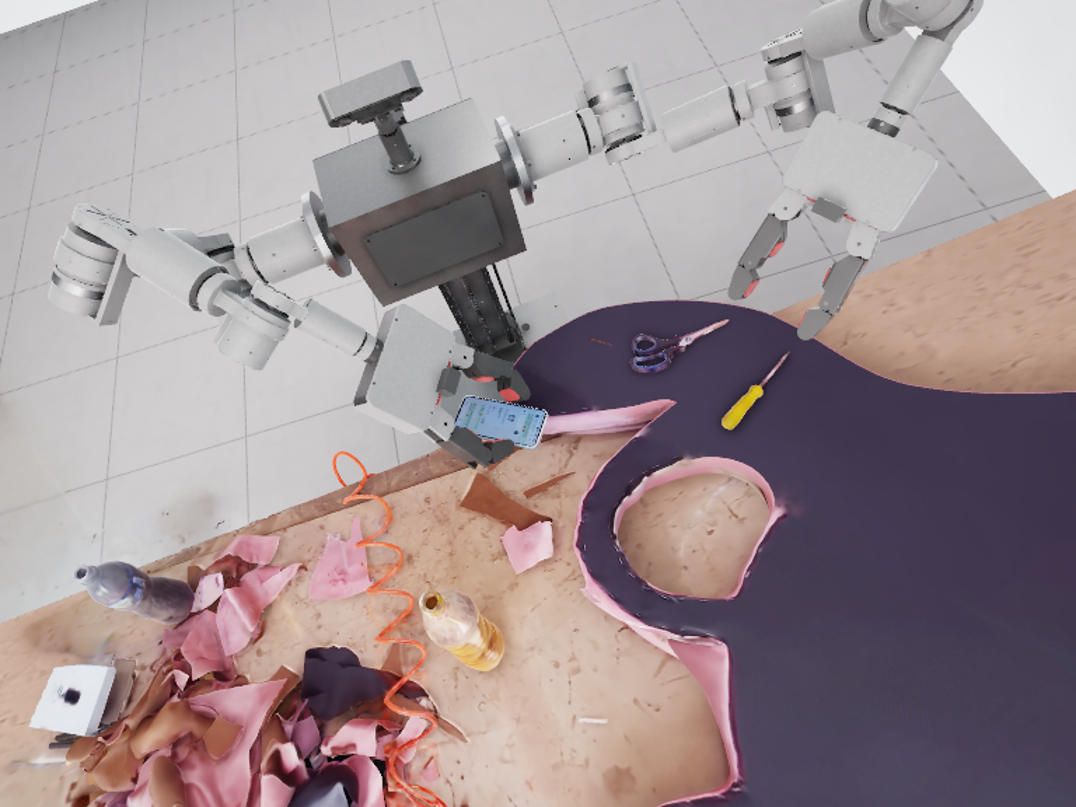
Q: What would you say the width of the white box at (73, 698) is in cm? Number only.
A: 14.5
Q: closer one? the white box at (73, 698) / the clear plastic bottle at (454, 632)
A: clear plastic bottle
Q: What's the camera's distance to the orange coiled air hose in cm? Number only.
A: 115.6
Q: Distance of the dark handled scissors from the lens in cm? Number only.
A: 121.5
